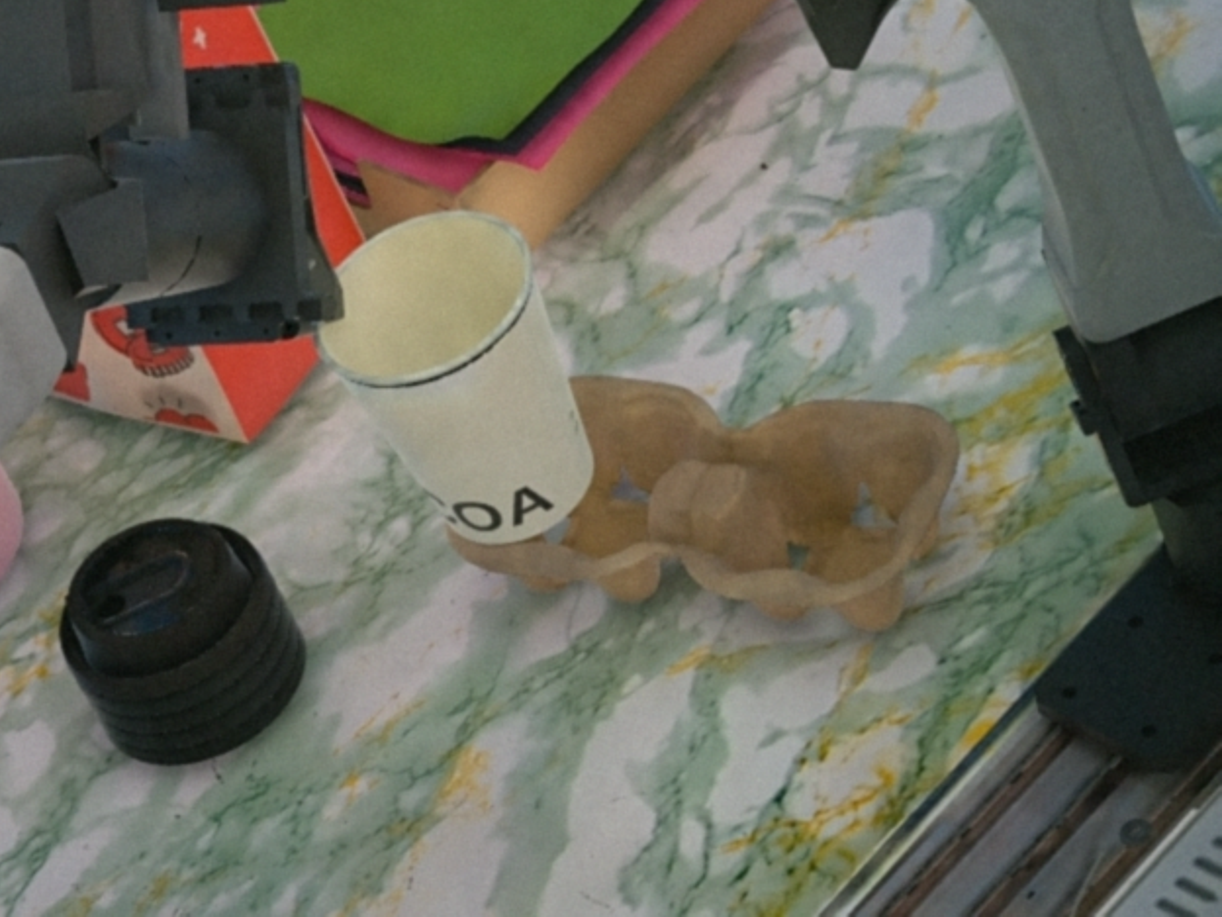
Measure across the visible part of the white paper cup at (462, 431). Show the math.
Actual size ≈ 12.8 cm
Edge pixels: (399, 223), (497, 544)
Size in the image = sqrt((497 - 399)^2 + (544 - 223)^2) = 336 px
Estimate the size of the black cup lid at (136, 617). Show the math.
Actual size ≈ 9.1 cm
Edge pixels: (62, 655), (262, 555)
Size in the image = sqrt((262 - 62)^2 + (655 - 555)^2) = 224 px
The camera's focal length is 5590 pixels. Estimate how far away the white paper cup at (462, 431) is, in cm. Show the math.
Distance = focal length * actual size / size in the image = 5590 * 12.8 / 336 = 213.0 cm
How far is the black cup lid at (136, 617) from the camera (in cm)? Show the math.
Distance = focal length * actual size / size in the image = 5590 * 9.1 / 224 = 227.1 cm
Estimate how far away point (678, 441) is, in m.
2.265
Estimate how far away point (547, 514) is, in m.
2.127
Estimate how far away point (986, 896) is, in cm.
206.9
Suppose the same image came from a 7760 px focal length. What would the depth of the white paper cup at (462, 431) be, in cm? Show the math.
Distance = focal length * actual size / size in the image = 7760 * 12.8 / 336 = 295.6 cm
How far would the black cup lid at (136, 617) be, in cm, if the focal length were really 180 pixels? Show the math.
Distance = focal length * actual size / size in the image = 180 * 9.1 / 224 = 7.3 cm
